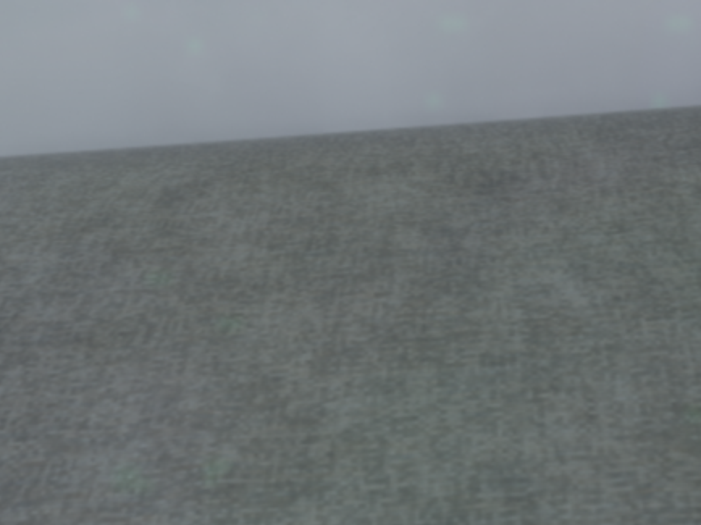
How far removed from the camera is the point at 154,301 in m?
0.317

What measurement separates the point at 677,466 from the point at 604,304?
60mm

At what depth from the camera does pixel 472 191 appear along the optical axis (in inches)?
13.31

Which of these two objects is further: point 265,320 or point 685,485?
point 265,320

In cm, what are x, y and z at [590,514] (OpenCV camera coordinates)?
(5.8, 6.1, 23.0)

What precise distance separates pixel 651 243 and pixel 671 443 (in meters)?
0.079

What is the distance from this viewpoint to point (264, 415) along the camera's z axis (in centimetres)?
27.2

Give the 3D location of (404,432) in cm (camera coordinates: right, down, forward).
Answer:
(1.5, 4.5, 25.9)

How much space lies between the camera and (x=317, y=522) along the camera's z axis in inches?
9.60

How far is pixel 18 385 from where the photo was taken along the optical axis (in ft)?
0.978

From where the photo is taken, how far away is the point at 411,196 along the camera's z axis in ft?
1.121

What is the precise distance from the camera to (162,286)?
0.322 metres

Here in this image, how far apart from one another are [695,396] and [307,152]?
0.638ft

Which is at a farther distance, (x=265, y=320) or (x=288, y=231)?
(x=288, y=231)

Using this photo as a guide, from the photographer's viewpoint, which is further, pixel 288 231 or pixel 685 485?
pixel 288 231

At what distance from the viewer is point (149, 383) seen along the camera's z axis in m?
0.289

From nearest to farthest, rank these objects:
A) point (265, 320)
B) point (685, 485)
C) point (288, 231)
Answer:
1. point (685, 485)
2. point (265, 320)
3. point (288, 231)

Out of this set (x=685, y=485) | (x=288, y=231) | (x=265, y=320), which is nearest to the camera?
(x=685, y=485)

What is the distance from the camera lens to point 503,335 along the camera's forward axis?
0.279 meters

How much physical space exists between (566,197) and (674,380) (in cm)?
9.0

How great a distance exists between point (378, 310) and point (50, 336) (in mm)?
100

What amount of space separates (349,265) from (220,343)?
0.157 ft

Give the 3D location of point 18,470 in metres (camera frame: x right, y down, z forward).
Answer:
(-0.087, 0.056, 0.274)
